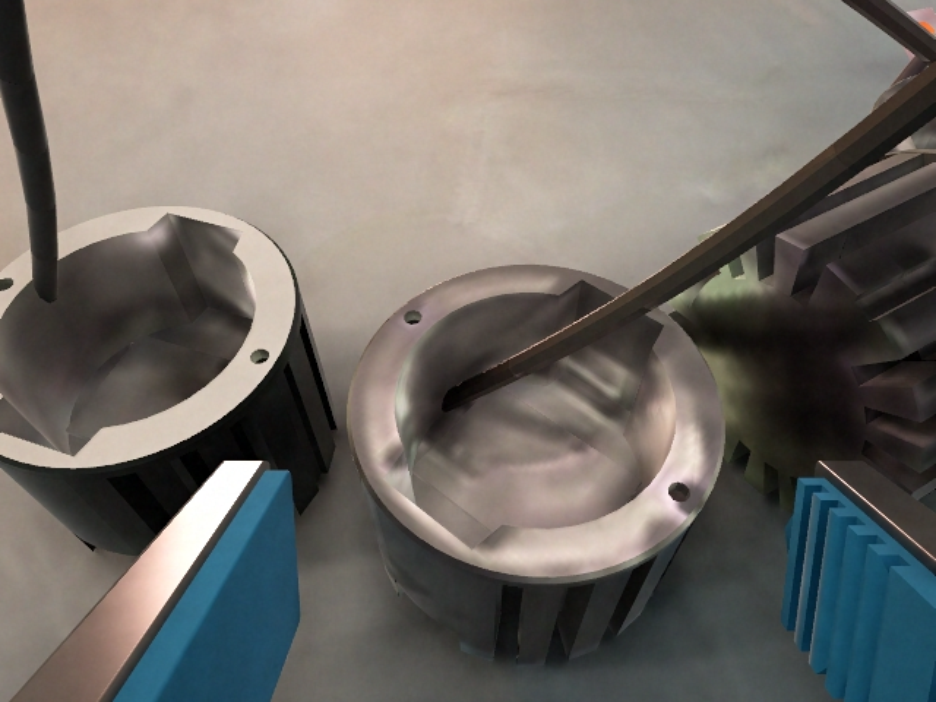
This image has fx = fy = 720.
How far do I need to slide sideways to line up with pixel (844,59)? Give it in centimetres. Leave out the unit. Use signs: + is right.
10.1
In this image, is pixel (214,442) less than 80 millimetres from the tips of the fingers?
Yes.
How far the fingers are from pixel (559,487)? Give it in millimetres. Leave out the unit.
23
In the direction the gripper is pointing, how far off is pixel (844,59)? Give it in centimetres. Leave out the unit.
14.5
